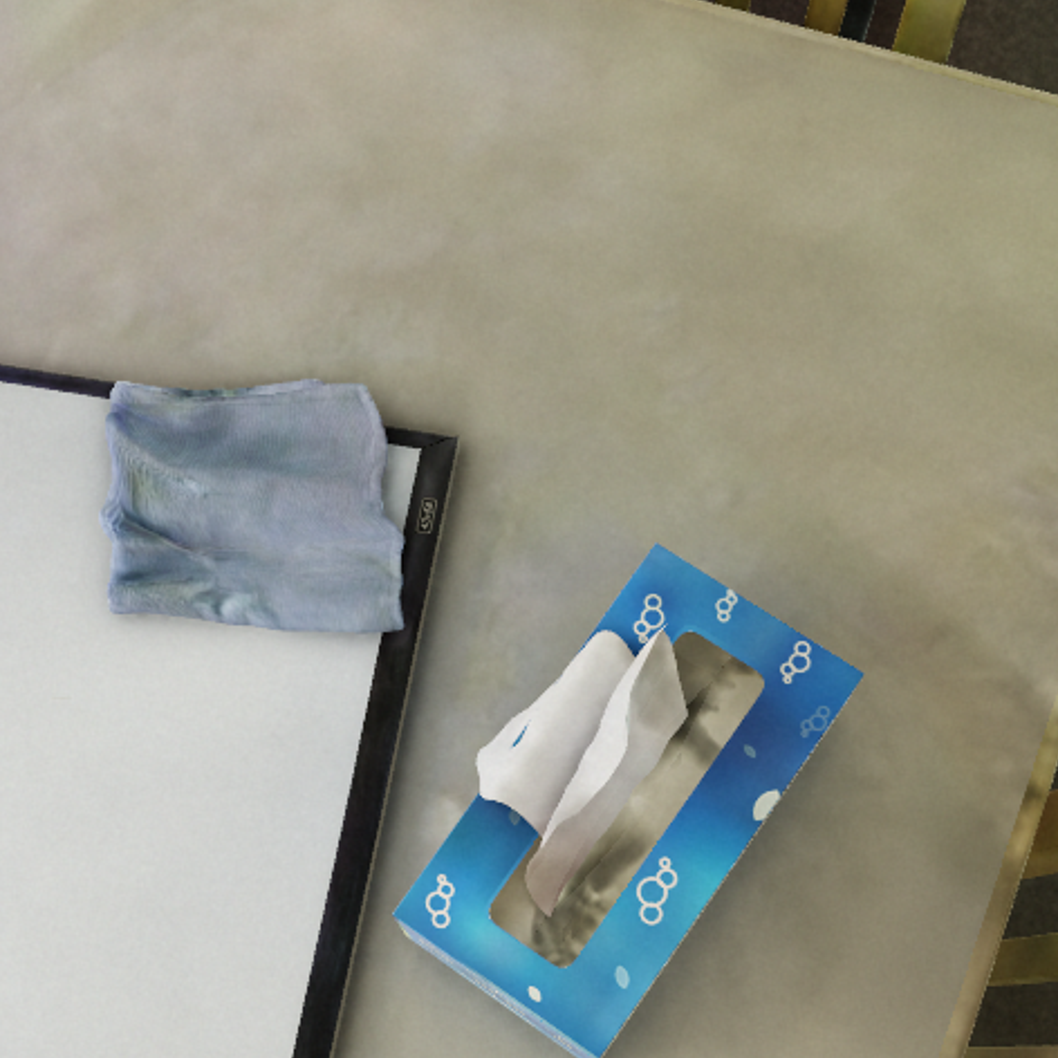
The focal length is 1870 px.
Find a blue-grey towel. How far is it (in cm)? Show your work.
Position in the image: (220, 489)
Edge pixels: (105, 500), (382, 507)
Apparent size = √((382 − 105)² + (507 − 500)²) = 277 px
Real size ≈ 15.2 cm
Depth = focal length × real size / apparent size = 1870 × 15.2 / 277 = 102.6 cm
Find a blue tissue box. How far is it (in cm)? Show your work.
Position in the image: (749, 740)
Edge pixels: (490, 994), (758, 607)
Apparent size = √((758 − 490)² + (994 − 607)²) = 471 px
Real size ≈ 22.8 cm
Depth = focal length × real size / apparent size = 1870 × 22.8 / 471 = 90.5 cm
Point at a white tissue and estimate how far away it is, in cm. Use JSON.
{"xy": [548, 785], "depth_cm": 89.2}
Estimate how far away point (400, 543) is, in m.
1.005
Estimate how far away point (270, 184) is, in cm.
109.0
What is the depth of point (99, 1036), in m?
0.979
